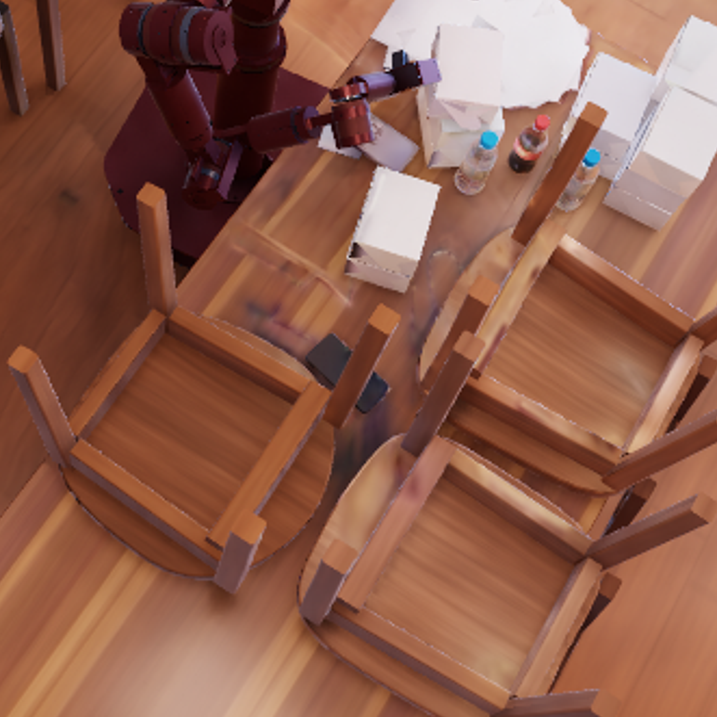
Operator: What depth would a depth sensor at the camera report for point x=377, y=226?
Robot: 2.34m
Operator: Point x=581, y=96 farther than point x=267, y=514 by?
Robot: 0.36m
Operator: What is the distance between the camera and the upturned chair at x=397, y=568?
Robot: 2.23m
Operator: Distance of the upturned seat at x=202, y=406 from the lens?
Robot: 2.28m
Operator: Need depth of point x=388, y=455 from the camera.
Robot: 2.30m
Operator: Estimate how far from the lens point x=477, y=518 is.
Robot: 2.29m
